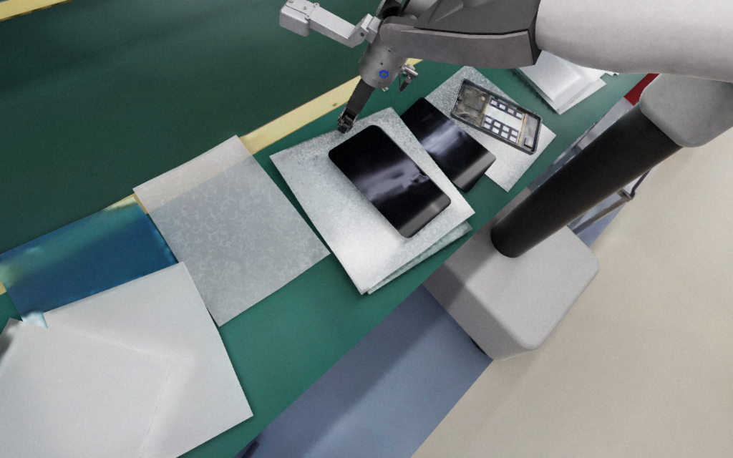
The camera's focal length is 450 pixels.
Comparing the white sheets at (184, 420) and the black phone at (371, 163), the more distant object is the black phone.
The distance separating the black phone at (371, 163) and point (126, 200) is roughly 0.382 m.
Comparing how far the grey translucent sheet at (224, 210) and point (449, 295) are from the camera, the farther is point (449, 295).
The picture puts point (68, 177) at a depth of 0.665 m.
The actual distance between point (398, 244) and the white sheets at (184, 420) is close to 0.387 m.
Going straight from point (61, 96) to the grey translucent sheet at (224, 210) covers 0.321 m.
